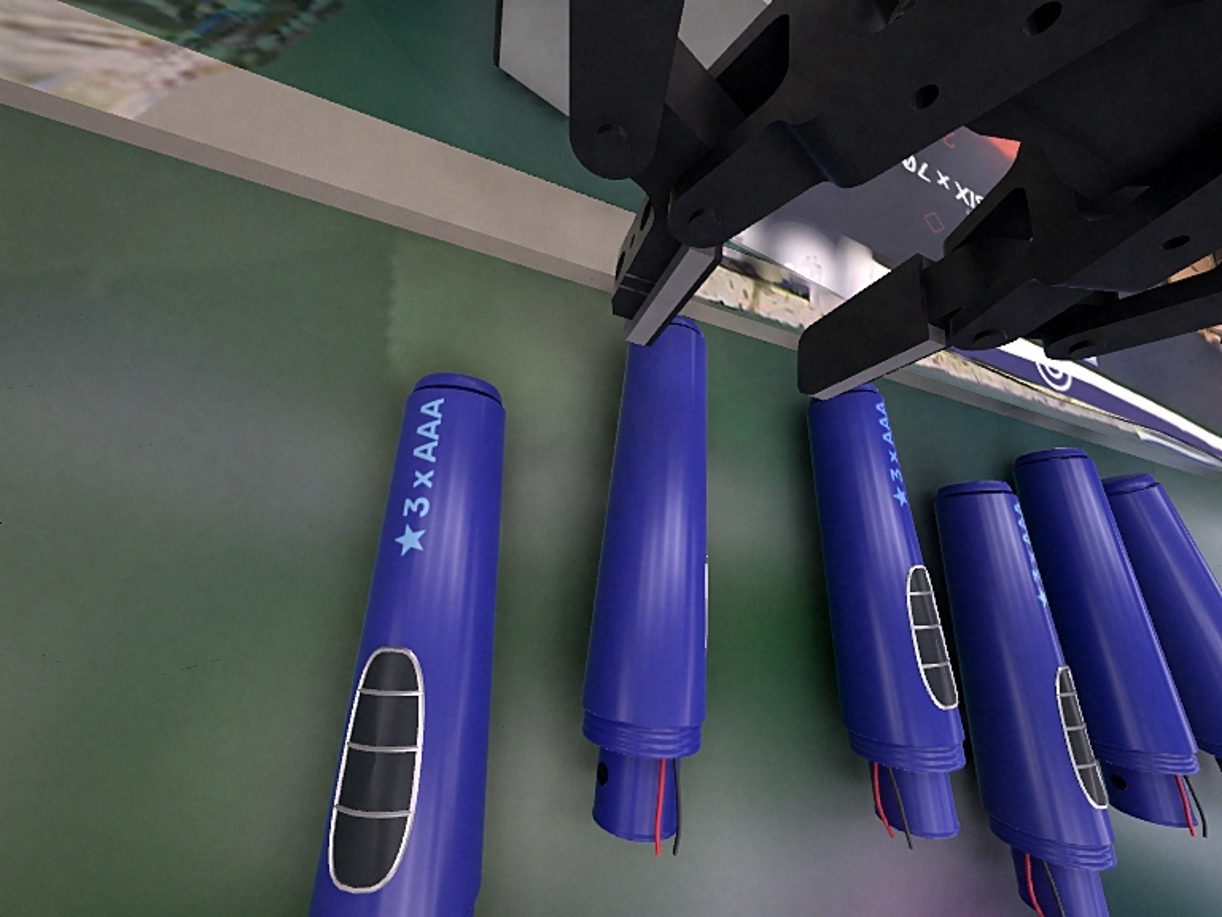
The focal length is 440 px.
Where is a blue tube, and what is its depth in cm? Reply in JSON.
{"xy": [653, 726], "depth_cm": 12.3}
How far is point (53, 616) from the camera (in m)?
0.120
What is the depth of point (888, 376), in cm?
24.2
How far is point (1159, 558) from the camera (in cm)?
23.9
